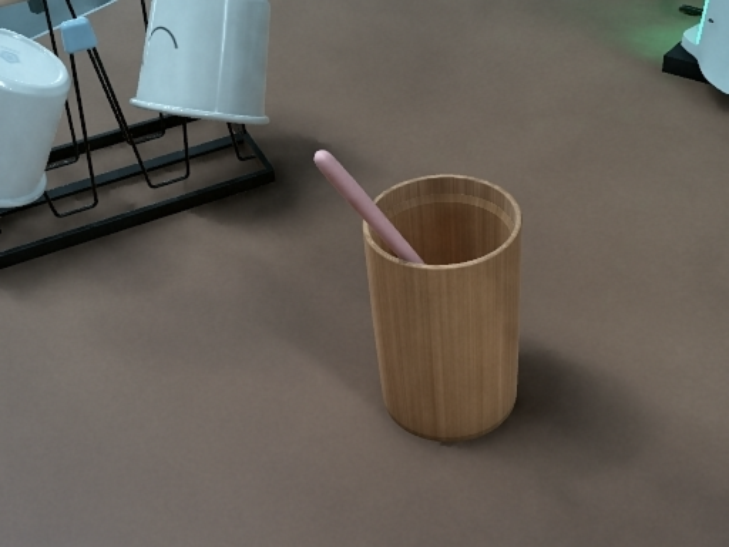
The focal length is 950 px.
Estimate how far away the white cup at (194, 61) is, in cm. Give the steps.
True span ≈ 8.6 cm
Endpoints: (142, 61), (267, 62)
Apparent span = √((267 - 142)² + (62 - 61)²) = 125 px
Depth = focal length · true span / apparent span = 950 · 8.6 / 125 = 65.4 cm
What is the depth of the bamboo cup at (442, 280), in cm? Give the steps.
True span ≈ 14.6 cm
Endpoints: (442, 175), (442, 441)
Apparent span = 441 - 175 = 266 px
Depth = focal length · true span / apparent span = 950 · 14.6 / 266 = 52.1 cm
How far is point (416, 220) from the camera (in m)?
0.521
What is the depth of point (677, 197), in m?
0.689
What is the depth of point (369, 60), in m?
0.895
